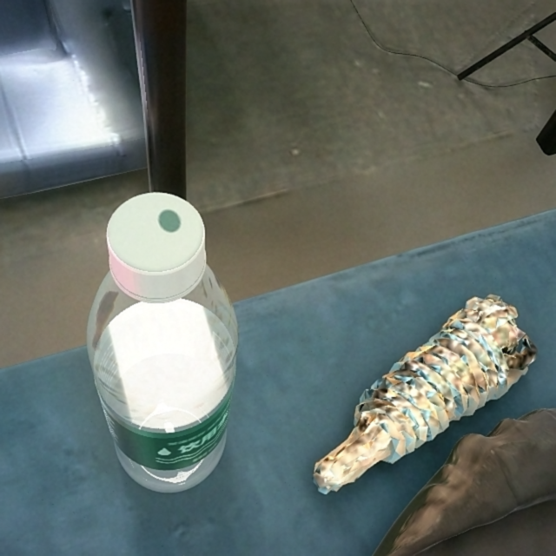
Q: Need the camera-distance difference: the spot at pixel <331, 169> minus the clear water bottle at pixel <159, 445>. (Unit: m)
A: 1.17 meters
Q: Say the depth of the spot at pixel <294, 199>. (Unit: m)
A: 1.42 meters
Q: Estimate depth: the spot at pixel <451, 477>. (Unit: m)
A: 0.37 meters
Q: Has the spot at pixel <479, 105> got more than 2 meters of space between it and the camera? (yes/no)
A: no
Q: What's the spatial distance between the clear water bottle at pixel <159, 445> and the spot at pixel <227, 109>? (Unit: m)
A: 1.30 meters
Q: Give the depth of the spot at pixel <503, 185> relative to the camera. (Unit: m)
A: 1.50 meters
